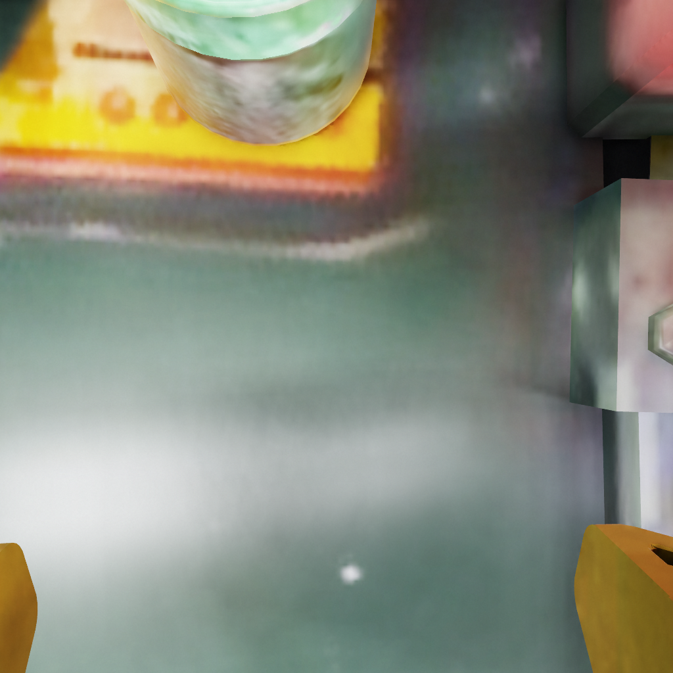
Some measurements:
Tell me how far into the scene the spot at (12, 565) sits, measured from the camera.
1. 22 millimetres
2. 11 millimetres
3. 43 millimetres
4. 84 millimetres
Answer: 4
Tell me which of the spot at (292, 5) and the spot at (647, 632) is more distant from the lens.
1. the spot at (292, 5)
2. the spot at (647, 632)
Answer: 1
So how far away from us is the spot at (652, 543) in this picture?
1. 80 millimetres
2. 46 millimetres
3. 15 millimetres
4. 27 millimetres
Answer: 1
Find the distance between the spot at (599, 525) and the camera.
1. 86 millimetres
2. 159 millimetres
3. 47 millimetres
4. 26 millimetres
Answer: 1
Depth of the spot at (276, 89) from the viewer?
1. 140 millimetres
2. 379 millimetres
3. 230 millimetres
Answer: 1
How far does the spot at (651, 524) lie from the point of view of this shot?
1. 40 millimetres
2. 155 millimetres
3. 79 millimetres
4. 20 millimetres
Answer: 2
